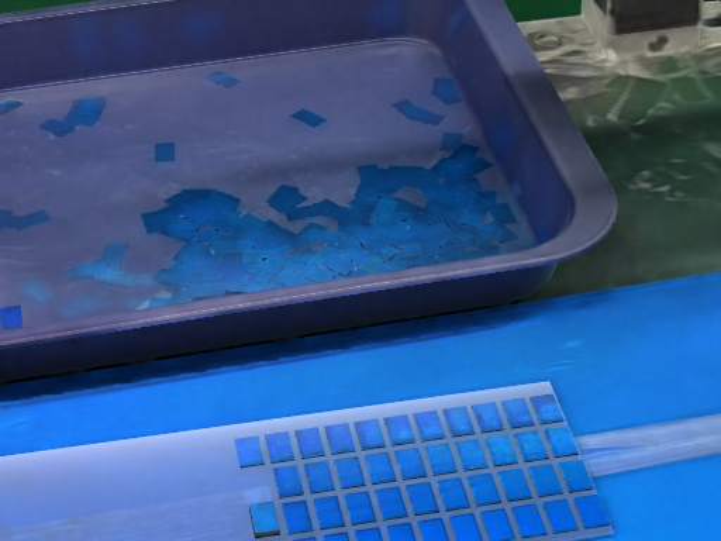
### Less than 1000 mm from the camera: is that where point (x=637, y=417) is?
Yep

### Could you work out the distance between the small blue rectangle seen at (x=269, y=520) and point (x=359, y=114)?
238 mm

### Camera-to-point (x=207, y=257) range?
697 mm

